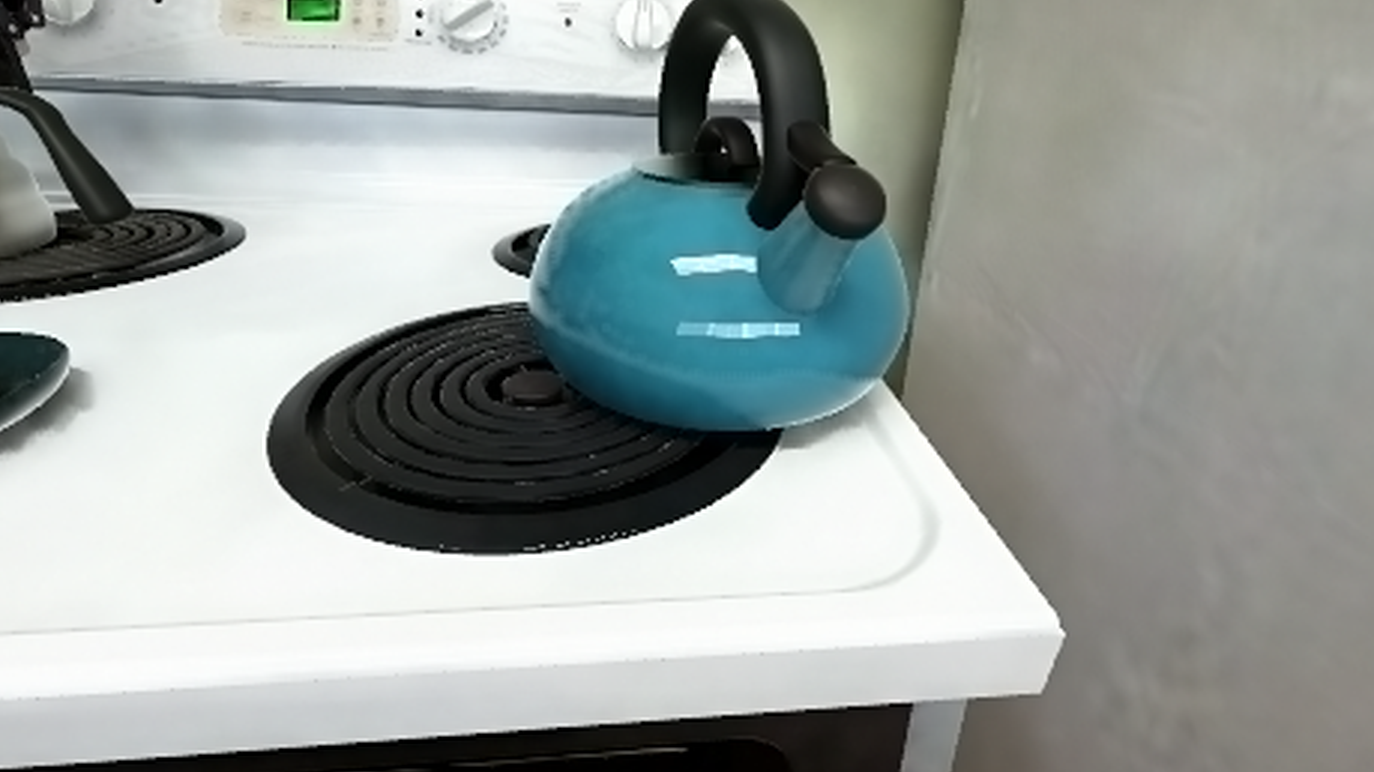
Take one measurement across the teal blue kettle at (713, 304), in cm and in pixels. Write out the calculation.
Physical size ≈ 14.7 cm
Endpoints: (643, 419), (829, 118)
Size in pixels = √((829 - 643)² + (419 - 118)²) = 354 px
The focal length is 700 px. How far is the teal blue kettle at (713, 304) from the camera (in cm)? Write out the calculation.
Distance from the camera = focal length × physical size / size in pixels = 700 × 14.7 / 354 = 29.1 cm
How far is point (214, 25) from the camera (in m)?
0.626
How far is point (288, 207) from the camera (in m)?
0.678
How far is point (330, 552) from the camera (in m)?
0.245
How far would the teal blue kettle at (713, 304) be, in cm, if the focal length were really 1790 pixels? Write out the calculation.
Distance from the camera = focal length × physical size / size in pixels = 1790 × 14.7 / 354 = 74.3 cm
